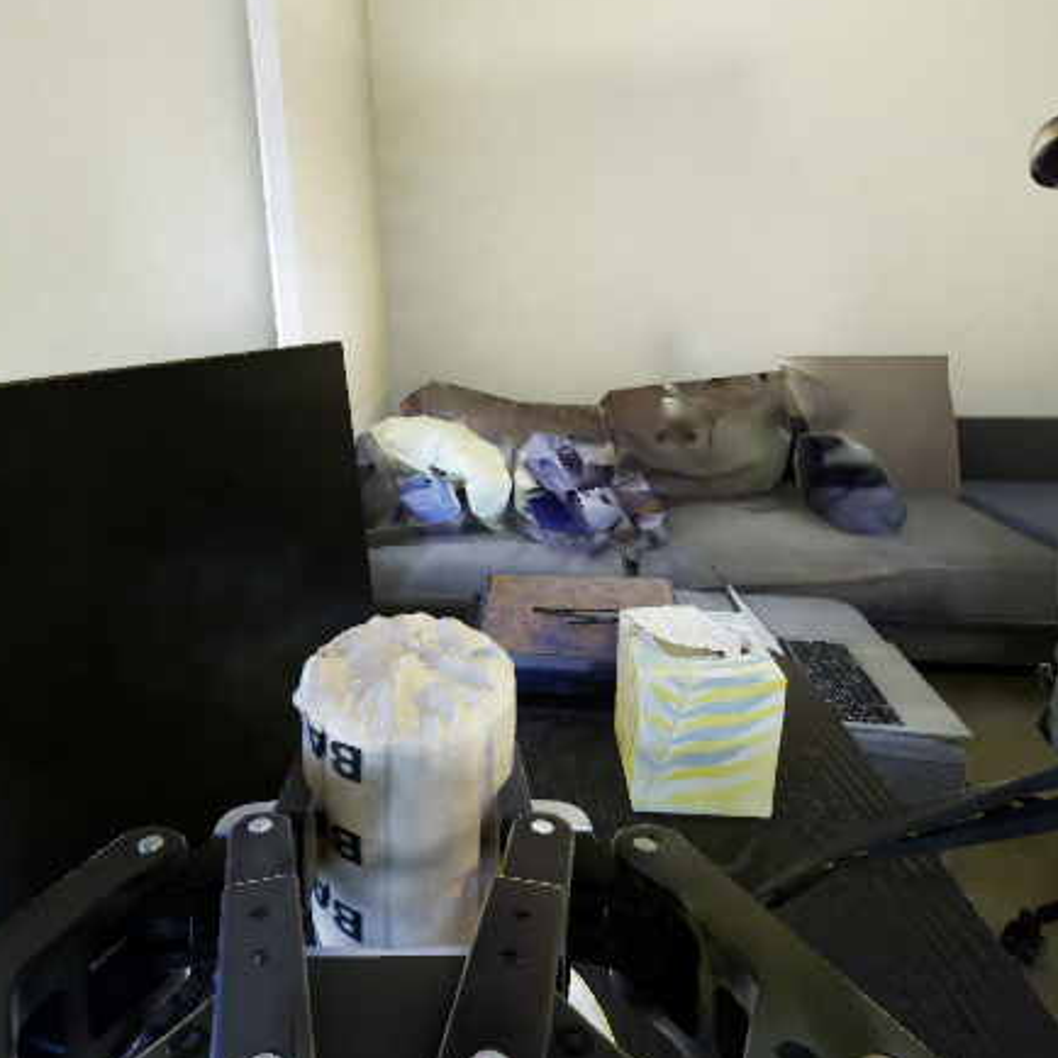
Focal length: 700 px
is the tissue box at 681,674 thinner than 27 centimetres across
yep
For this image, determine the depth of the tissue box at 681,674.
54.9 centimetres
